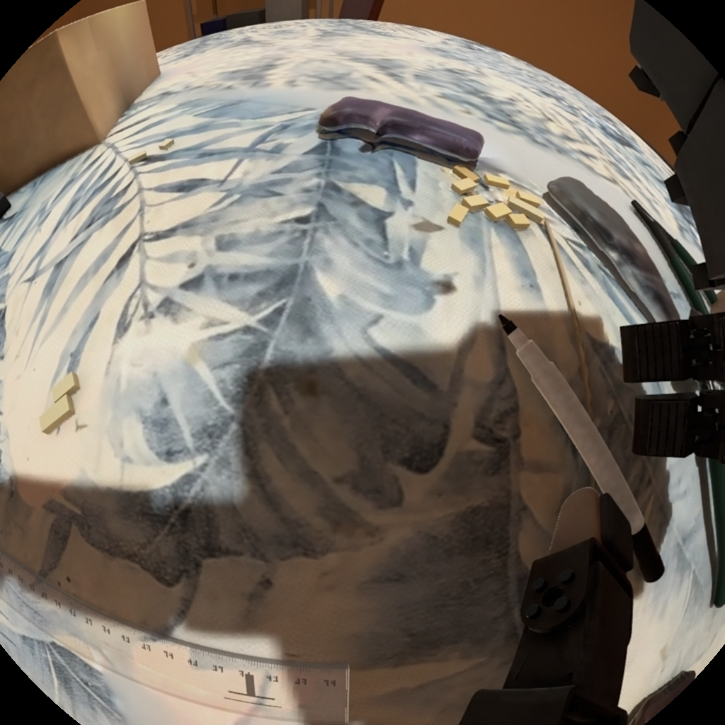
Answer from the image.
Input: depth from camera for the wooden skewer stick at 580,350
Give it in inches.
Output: approximately 4.6 in
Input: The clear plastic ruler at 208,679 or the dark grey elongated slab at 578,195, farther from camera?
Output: the dark grey elongated slab
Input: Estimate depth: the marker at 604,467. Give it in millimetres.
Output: approximately 88 mm
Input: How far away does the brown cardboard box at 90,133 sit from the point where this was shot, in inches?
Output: approximately 5.7 in
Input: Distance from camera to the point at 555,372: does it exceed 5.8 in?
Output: no
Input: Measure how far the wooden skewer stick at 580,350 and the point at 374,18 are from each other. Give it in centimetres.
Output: approximately 105.9 cm
